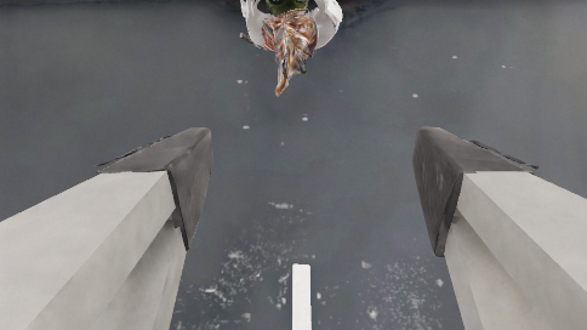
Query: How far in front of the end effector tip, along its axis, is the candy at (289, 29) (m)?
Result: approx. 0.056 m
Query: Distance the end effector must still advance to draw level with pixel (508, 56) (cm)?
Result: approx. 29.2 cm
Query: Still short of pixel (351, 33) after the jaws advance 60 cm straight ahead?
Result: no
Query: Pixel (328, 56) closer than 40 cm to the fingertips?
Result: yes
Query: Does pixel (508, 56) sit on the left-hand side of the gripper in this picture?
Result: no
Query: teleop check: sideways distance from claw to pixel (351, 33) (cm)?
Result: right 3.6 cm
